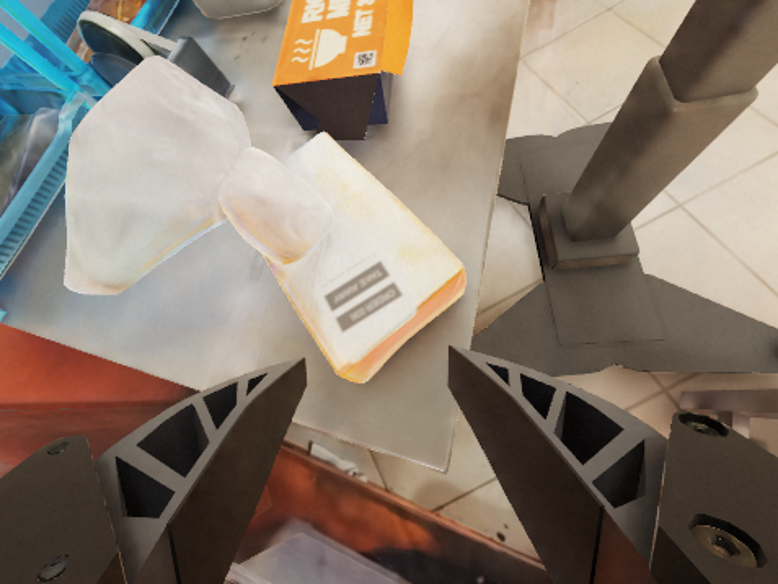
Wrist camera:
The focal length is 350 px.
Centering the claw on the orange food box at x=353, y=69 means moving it 0.5 inches to the left and 6.7 inches up.
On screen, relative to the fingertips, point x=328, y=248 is higher.
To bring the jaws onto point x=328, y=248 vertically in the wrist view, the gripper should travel 0.7 inches up.
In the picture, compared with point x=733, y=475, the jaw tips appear higher.
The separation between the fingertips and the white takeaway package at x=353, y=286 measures 5.3 inches.
